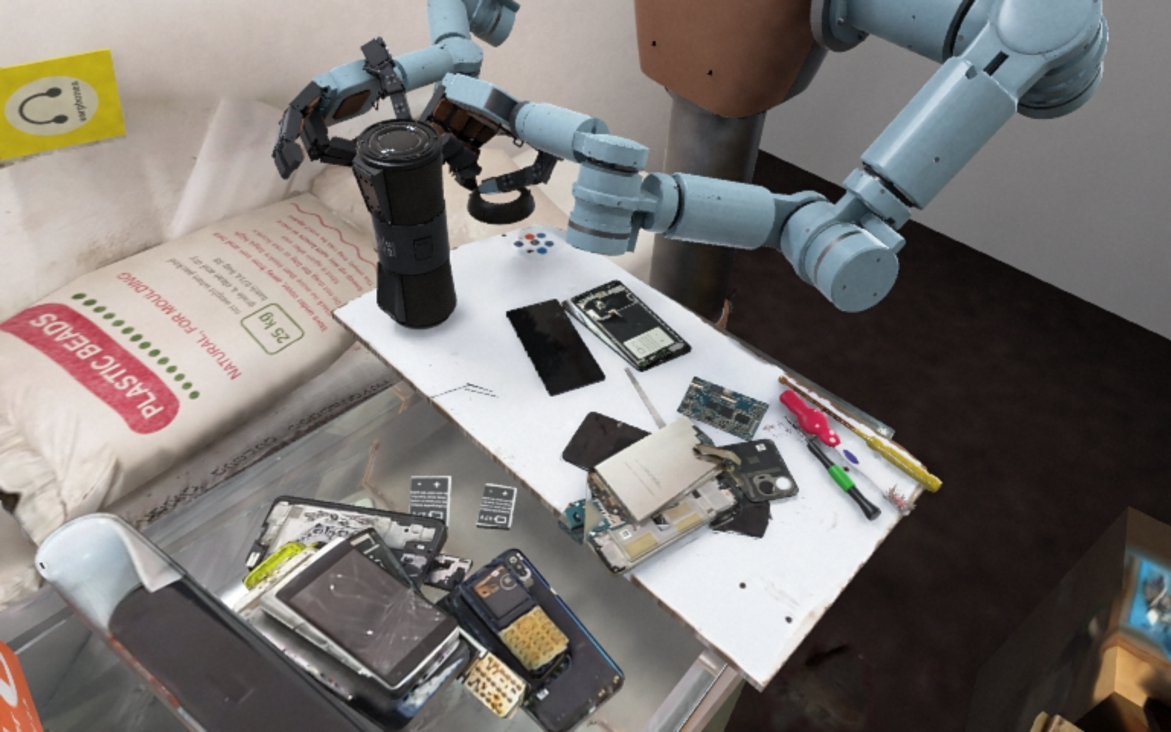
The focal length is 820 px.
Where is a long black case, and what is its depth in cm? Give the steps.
Pixel: (185, 616)
Endpoints: (154, 695), (231, 608)
Apparent span = sqrt((231 - 154)^2 + (695 - 608)^2) = 116 px
Actual span: about 8.9 cm
Distance from the camera = focal length * actual span / apparent span = 820 * 8.9 / 116 = 62.9 cm
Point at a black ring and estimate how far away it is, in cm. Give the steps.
Pixel: (474, 209)
Endpoints: (466, 205), (535, 207)
Apparent span = sqrt((535 - 466)^2 + (207 - 205)^2) = 69 px
Actual span: about 8.2 cm
Distance from the camera = focal length * actual span / apparent span = 820 * 8.2 / 69 = 97.4 cm
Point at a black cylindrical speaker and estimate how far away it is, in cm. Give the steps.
Pixel: (418, 253)
Endpoints: (393, 119), (413, 329)
Apparent span = sqrt((413 - 393)^2 + (329 - 119)^2) = 211 px
Actual span: about 24.2 cm
Distance from the camera = focal length * actual span / apparent span = 820 * 24.2 / 211 = 94.0 cm
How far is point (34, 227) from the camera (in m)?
1.52
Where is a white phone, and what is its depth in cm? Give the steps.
Pixel: (349, 630)
Endpoints: (329, 658), (391, 572)
Apparent span = sqrt((391 - 329)^2 + (658 - 572)^2) = 106 px
Actual span: about 8.5 cm
Distance from the camera = focal length * actual span / apparent span = 820 * 8.5 / 106 = 65.8 cm
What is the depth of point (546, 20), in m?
2.25
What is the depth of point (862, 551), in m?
0.81
